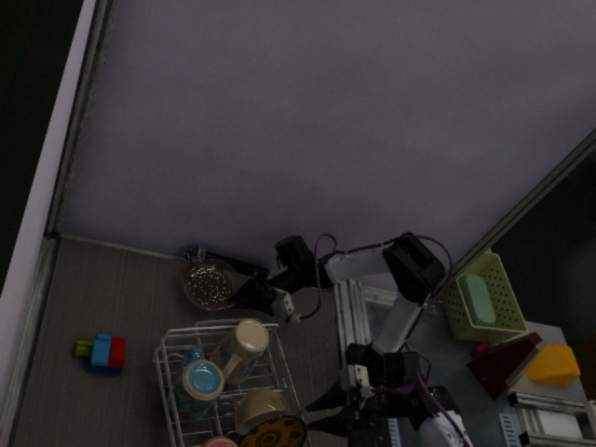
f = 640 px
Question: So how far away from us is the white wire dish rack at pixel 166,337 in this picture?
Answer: 4.3 feet.

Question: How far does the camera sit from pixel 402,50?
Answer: 3.9 feet.

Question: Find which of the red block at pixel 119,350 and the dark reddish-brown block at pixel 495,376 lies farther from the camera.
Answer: The dark reddish-brown block.

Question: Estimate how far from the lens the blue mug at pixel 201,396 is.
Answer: 4.0 feet.

